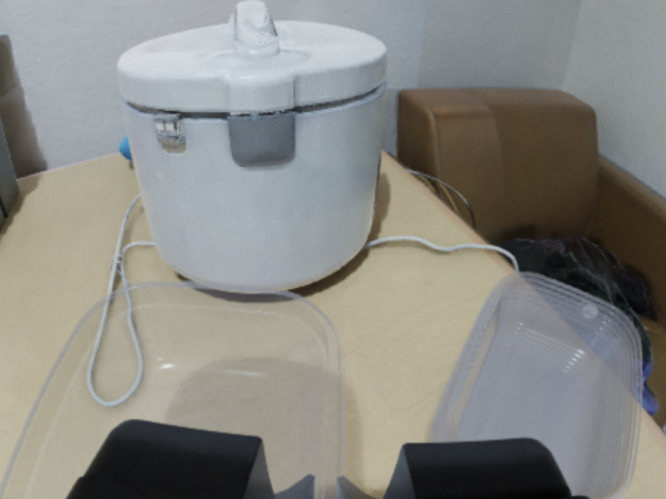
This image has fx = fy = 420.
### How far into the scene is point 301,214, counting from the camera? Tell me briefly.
Roughly 13.9 inches from the viewpoint.

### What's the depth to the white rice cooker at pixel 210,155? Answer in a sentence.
Its depth is about 11.9 inches.

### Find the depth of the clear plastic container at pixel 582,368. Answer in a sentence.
Its depth is about 12.8 inches.

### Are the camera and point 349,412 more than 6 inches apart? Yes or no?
Yes

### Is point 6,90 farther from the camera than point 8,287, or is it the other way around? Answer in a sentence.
Point 6,90 is deeper.

